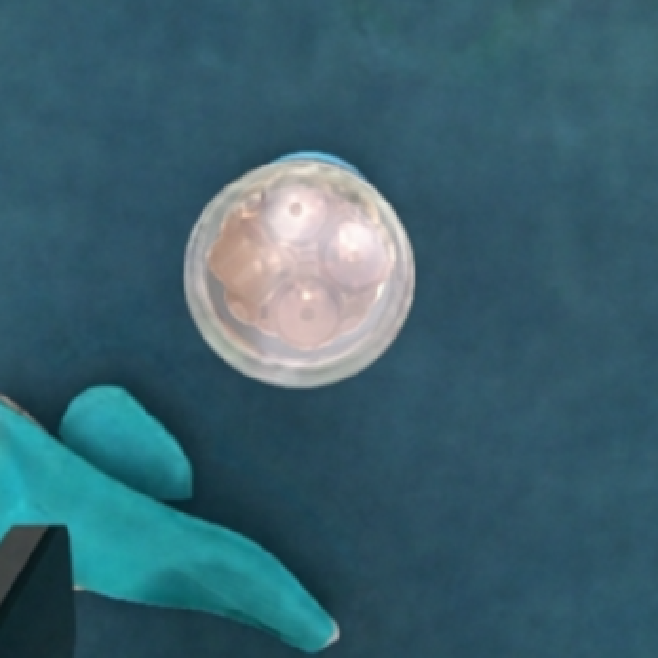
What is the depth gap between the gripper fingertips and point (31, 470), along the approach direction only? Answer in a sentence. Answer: The approach-axis offset between the TCP and point (31, 470) is 17.2 cm.
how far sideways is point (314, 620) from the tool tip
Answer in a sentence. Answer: For the fingers to line up with point (314, 620), the hand should shift 0.7 cm left.
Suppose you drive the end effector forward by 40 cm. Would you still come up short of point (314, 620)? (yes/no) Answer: no
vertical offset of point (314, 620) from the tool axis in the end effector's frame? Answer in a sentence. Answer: The vertical component of point (314, 620)'s offset from the gripper axis, in the wrist image, is 12.2 cm down.
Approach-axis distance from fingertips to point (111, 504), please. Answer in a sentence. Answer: The fingertips would come level with point (111, 504) after a forward move of 16.6 cm.
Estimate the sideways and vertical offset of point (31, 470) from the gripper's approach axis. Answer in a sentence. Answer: It's 11.0 cm left and 6.3 cm down in the gripper's frame.
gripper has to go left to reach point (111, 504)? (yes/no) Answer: yes
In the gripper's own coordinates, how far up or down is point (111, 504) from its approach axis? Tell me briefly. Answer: The gripper should go 7.4 cm down.
